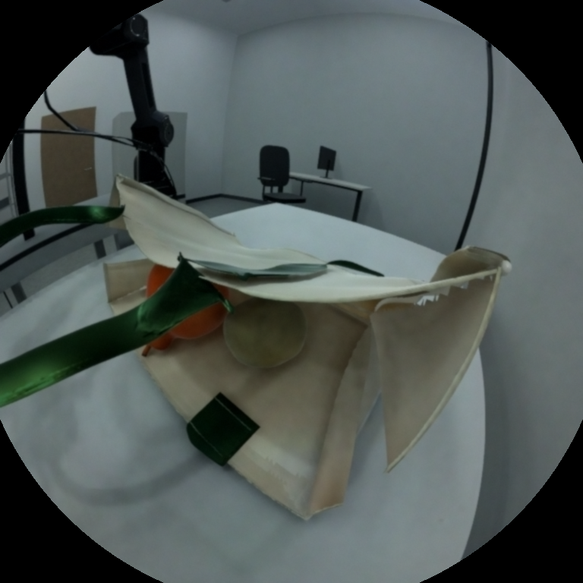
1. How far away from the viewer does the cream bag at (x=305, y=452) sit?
0.120 metres
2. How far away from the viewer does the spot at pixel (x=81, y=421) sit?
0.099 metres
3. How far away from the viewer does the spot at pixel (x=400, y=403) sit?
0.060 metres
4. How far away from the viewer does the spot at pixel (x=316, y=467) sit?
0.113 metres
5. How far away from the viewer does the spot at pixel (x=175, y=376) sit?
0.152 metres
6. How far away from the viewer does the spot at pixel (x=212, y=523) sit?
0.074 metres
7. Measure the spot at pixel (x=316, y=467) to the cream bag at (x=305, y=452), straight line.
0.013 metres
